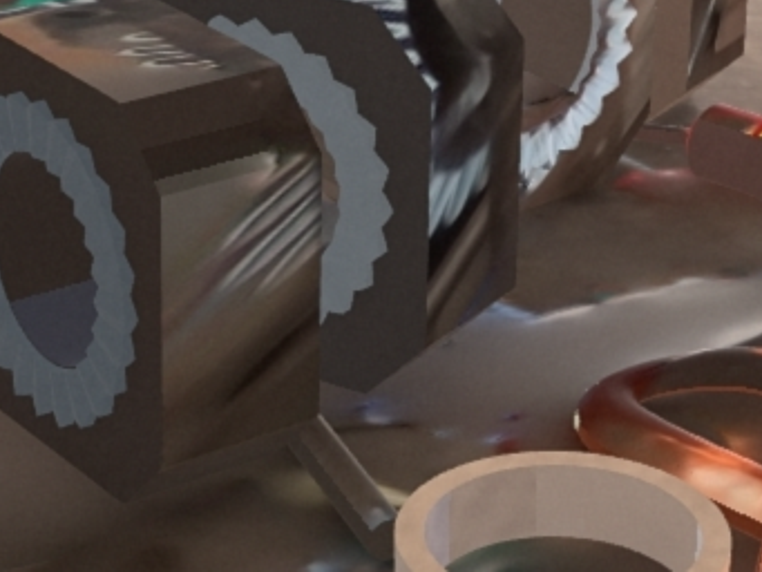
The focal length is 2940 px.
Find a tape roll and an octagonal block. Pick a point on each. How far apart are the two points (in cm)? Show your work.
Tape roll: pixel (577, 479), depth ~ 85.7 cm
Octagonal block: pixel (164, 206), depth ~ 82.5 cm
Gap in the image plane ~ 14.2 cm
Depth gap = 85.7 - 82.5 = 3.2 cm
Straight-line distance = sqrt(gap in the image plane**2 + depth gap**2) = sqrt(14.2**2 + 3.2**2) = 14.6 cm
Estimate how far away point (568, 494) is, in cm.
85.9
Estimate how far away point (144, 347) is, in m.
0.845
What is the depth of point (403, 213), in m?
0.918
